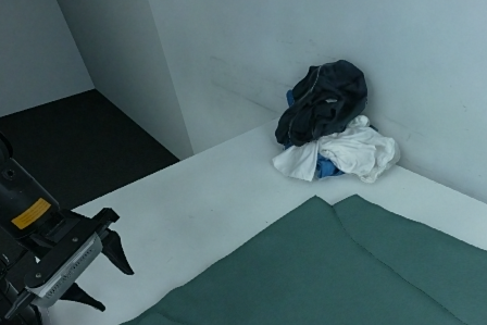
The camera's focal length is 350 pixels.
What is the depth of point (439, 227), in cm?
66.7
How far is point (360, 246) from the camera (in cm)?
65.2
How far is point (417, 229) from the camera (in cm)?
65.6
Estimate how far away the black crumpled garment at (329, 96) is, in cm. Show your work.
True span ≈ 23.3 cm
Edges: (293, 144), (354, 66)
Span in pixels = sqrt((354 - 293)^2 + (144 - 66)^2) = 99 px
Distance = focal length * true span / span in pixels = 350 * 23.3 / 99 = 82.4 cm
